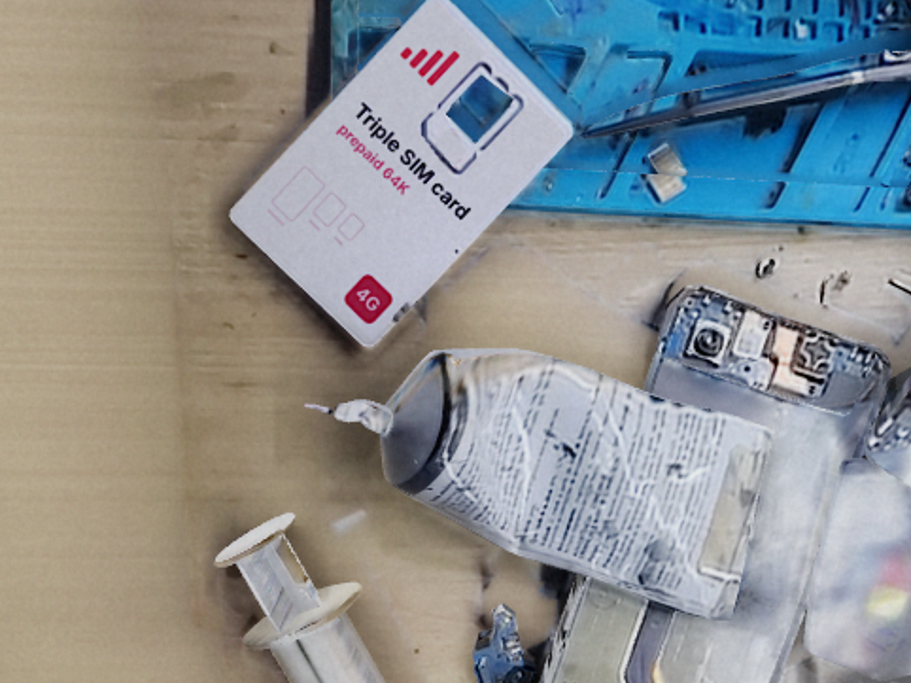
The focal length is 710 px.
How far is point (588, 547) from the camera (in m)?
0.201
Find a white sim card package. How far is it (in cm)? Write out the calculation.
Pixel: (358, 237)
Edge pixels: (296, 283), (508, 58)
Apparent size = sqrt((508 - 296)**2 + (283 - 58)**2) = 309 px
True size ~ 8.7 cm
Distance from the camera = focal length * true size / apparent size = 710 * 8.7 / 309 = 20.0 cm
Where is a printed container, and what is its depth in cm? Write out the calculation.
Pixel: (681, 483)
Edge pixels: (359, 400), (750, 527)
Apparent size = sqrt((750 - 359)**2 + (527 - 400)**2) = 411 px
True size ~ 11.8 cm
Distance from the camera = focal length * true size / apparent size = 710 * 11.8 / 411 = 20.4 cm
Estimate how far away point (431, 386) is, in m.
0.176
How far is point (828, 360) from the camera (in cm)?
21.4
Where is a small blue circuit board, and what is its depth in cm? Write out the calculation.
Pixel: (499, 668)
Edge pixels: (474, 663), (521, 647)
Apparent size = sqrt((521 - 474)**2 + (663 - 647)**2) = 50 px
True size ~ 1.5 cm
Distance from the camera = focal length * true size / apparent size = 710 * 1.5 / 50 = 21.3 cm
